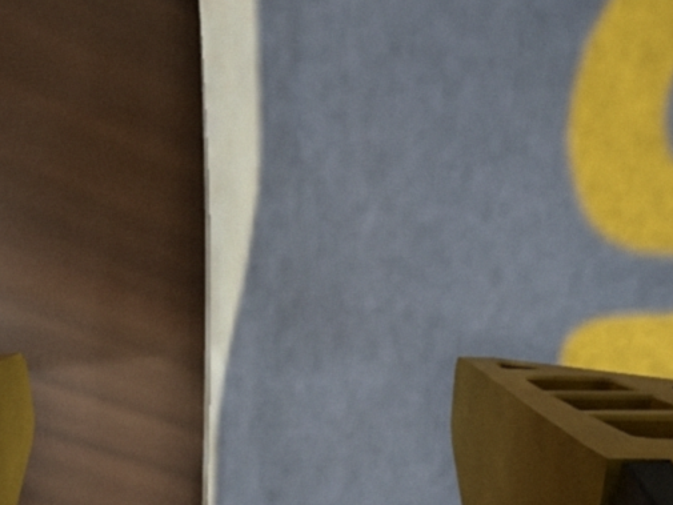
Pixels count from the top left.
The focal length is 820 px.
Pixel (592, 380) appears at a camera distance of 105 millimeters.
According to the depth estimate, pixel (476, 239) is 134 millimeters from the camera.
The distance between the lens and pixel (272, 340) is 132 millimeters.
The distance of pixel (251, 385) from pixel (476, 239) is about 44 millimeters.
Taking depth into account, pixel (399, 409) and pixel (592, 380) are 43 millimeters apart.
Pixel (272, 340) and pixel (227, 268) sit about 14 millimeters from each other.
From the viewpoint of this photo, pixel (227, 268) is 127 millimeters away.
